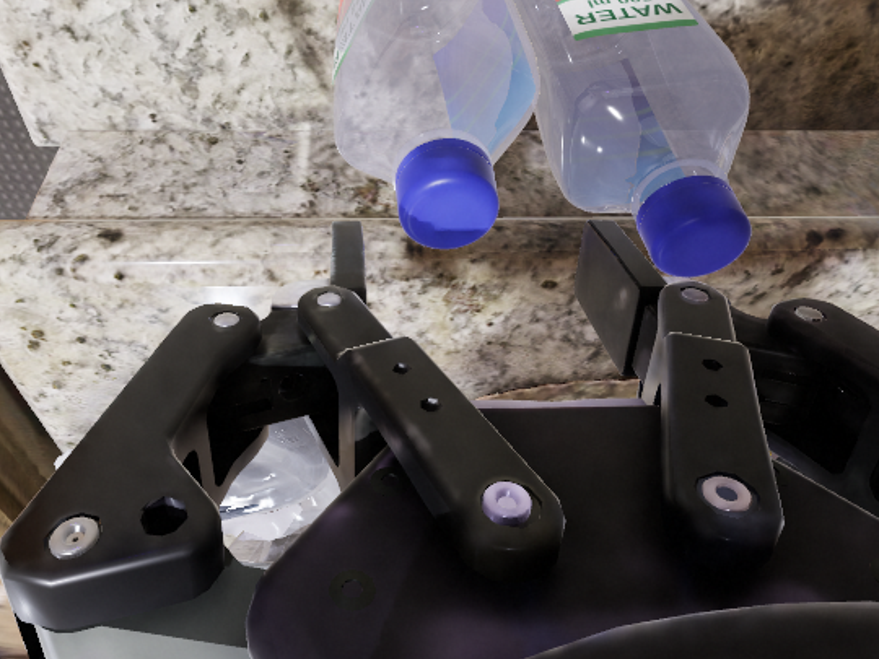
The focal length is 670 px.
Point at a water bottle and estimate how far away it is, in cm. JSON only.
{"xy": [411, 7], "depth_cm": 21.1}
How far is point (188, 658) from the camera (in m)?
0.07
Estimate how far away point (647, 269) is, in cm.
14.1
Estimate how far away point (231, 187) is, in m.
0.35
